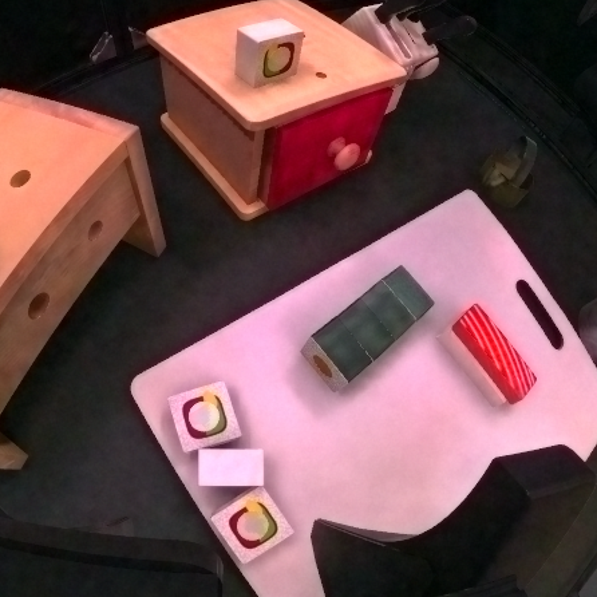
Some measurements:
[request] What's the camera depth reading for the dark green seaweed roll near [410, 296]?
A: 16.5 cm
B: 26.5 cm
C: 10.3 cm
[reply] B
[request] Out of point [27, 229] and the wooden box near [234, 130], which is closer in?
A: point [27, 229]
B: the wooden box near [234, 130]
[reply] A
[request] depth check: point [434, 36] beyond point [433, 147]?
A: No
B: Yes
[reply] A
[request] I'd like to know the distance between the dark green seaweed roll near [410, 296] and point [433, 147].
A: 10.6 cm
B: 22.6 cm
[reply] B
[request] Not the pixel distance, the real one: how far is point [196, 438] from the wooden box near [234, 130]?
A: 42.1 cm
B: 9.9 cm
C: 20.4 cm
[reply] C
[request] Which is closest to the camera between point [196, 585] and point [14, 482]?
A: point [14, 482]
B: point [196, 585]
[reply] B
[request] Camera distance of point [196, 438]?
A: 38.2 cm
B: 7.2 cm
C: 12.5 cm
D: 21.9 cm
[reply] D
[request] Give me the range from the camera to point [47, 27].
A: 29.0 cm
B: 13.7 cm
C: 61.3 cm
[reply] A
